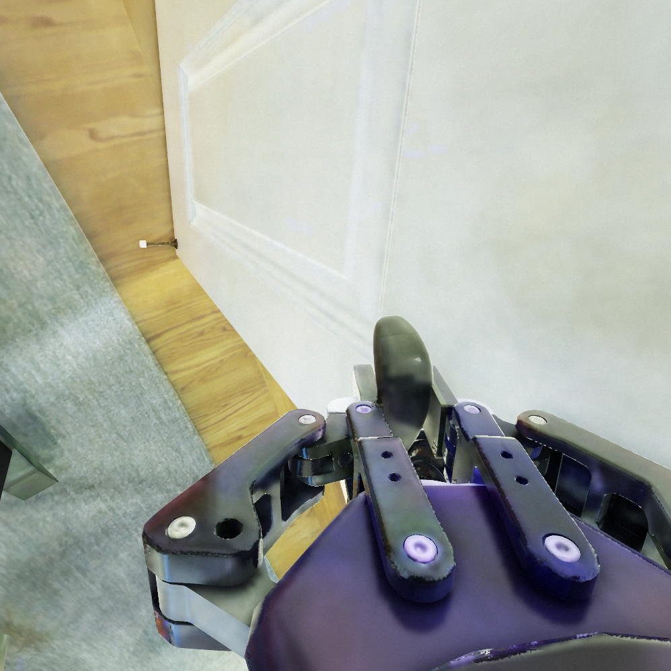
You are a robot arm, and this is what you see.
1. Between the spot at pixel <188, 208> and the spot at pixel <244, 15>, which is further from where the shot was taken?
spot at pixel <188, 208>
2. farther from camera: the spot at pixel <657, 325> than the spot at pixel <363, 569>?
yes
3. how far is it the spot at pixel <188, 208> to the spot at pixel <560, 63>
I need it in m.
0.704
